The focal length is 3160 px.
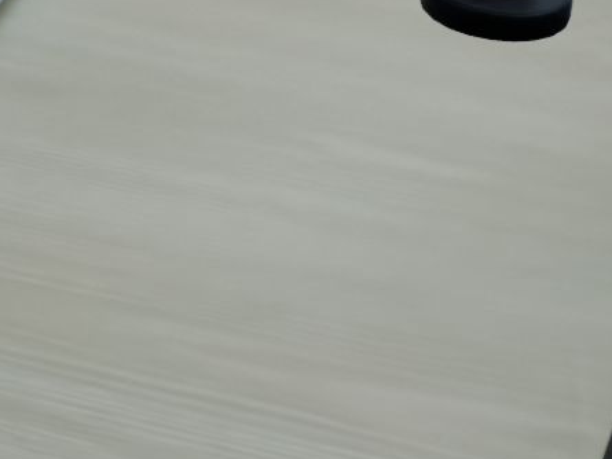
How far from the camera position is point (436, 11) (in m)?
0.615

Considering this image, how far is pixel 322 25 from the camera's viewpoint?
166.5cm

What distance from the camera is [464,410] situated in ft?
4.340

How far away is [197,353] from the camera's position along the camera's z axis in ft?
4.394

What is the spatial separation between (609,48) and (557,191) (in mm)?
183

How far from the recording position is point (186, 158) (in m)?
1.505

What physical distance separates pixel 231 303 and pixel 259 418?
9.7 cm

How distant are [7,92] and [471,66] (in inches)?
9.84

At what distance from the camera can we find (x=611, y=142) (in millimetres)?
1575

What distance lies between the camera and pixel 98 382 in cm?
130.8

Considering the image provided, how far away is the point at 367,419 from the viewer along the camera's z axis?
1.307m

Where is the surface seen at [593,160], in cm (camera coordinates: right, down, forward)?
(14.1, -3.4, 155.4)

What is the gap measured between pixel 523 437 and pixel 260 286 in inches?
6.09

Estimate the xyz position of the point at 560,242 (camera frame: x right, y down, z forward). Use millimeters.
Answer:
(118, 6, 1470)

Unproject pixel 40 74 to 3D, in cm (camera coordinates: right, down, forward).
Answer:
(-13.2, -7.7, 157.1)

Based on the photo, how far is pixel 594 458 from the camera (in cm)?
130.0
